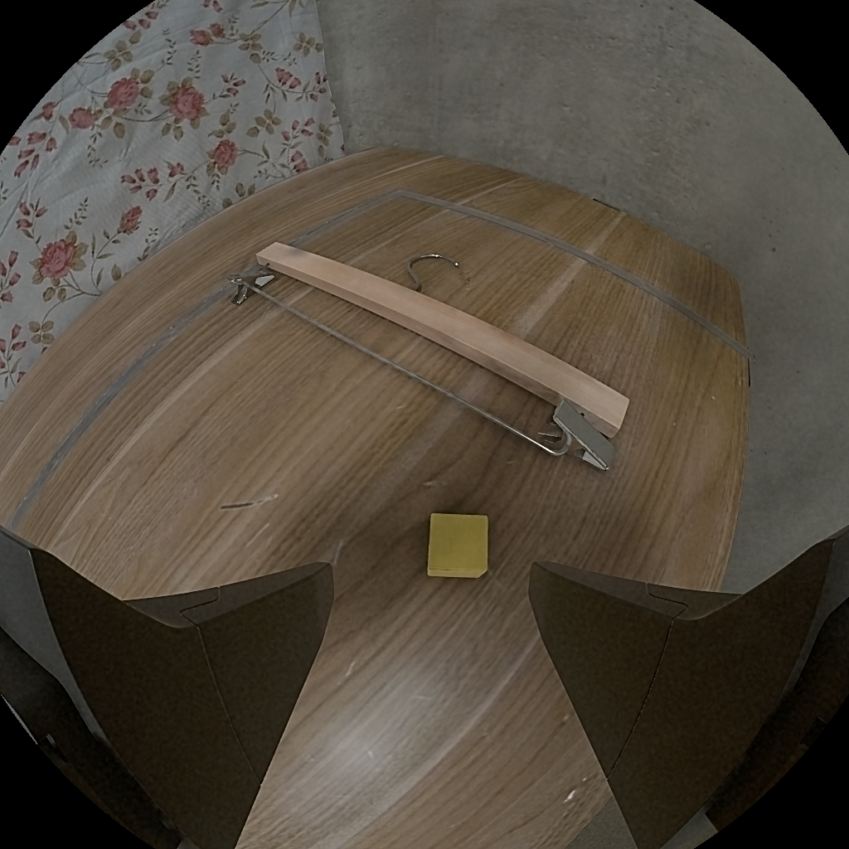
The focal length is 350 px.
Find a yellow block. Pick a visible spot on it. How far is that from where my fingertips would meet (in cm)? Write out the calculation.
Where the fingertips would meet: at (431, 586), depth ≈ 8.2 cm
Yellow block: at (460, 558), depth ≈ 13.8 cm
Forward = object depth - fingertip depth = 13.8 - 8.2 = 5.6 cm
Right of the fingertips ≈ 1.3 cm
Down from the fingertips ≈ 1.5 cm
Straight-line distance = √(forward² + right² + down²) = √(5.6² + 1.3² + 1.5²) = 5.9 cm
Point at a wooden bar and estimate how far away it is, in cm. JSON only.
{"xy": [508, 358], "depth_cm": 21.0}
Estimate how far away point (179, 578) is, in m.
0.150
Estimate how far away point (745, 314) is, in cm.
36.0
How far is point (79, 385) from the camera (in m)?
0.230
